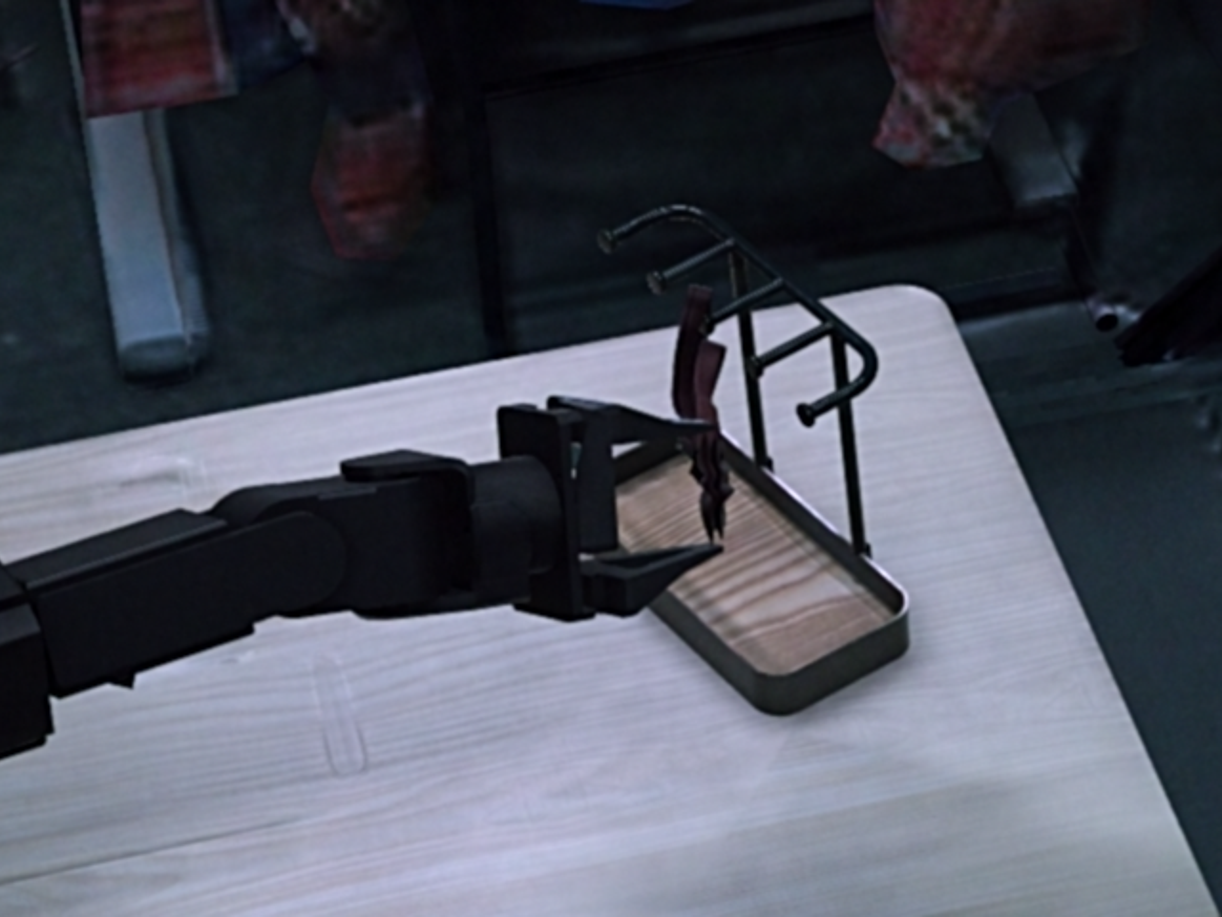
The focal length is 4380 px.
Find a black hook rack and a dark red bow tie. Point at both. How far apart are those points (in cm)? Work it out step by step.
Black hook rack: pixel (827, 619), depth ≈ 234.4 cm
Dark red bow tie: pixel (692, 369), depth ≈ 227.9 cm
Offset across the image ≈ 15.2 cm
Depth offset = 234.4 − 227.9 = 6.5 cm
Distance = √(offset across the image² + depth offset²) = √(15.2² + 6.5²) = 16.5 cm
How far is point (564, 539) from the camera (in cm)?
210.5
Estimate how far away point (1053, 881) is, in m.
2.201
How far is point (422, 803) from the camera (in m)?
2.276
